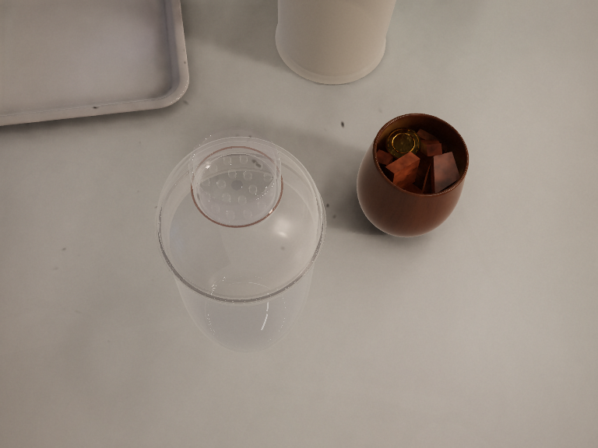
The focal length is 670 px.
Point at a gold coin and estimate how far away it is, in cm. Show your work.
Position in the image: (394, 146)
Endpoints: (385, 146), (420, 138)
Size in the image = √((420 − 385)² + (146 − 138)²) = 36 px
Physical size ≈ 2.5 cm
Depth = focal length × physical size / size in the image = 670 × 2.5 / 36 = 46.5 cm
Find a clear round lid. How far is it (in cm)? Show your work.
Position in the image: (216, 264)
Endpoints: (181, 283), (298, 159)
Size in the image = √((298 − 181)² + (283 − 159)²) = 170 px
Physical size ≈ 8.3 cm
Depth = focal length × physical size / size in the image = 670 × 8.3 / 170 = 32.7 cm
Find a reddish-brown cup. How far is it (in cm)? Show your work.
Position in the image: (386, 216)
Endpoints: (384, 231), (441, 119)
Size in the image = √((441 − 384)² + (231 − 119)²) = 126 px
Physical size ≈ 8.9 cm
Depth = focal length × physical size / size in the image = 670 × 8.9 / 126 = 47.3 cm
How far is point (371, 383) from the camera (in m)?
0.471
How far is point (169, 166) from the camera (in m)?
0.534
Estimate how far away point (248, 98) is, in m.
0.563
